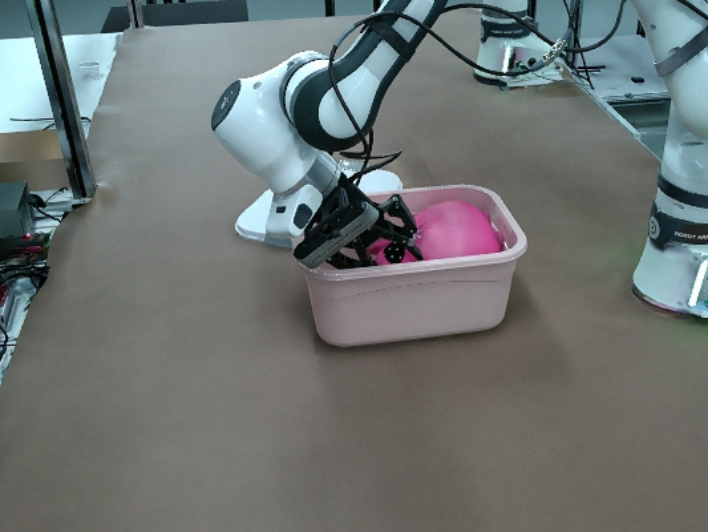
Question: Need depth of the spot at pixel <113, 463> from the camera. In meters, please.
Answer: 1.09 m

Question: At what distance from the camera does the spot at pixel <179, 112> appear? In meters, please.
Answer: 2.12 m

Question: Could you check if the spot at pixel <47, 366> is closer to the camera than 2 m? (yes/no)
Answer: yes

